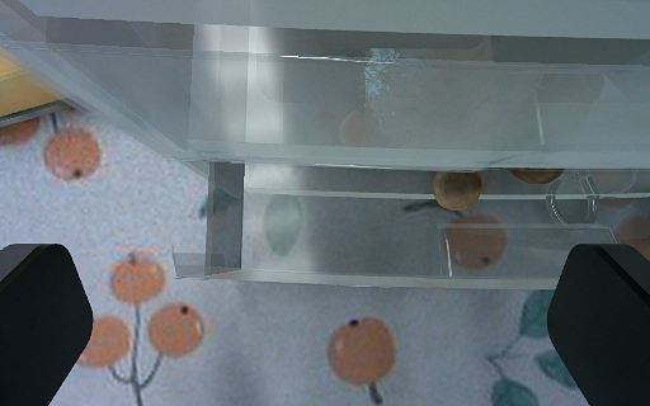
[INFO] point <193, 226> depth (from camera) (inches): 6
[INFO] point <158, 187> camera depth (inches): 6
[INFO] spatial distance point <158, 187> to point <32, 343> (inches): 4
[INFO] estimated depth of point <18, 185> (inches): 6
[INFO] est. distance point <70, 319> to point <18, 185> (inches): 5
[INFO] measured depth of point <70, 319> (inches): 3
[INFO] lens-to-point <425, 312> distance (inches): 6
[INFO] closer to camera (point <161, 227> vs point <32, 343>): point <32, 343>
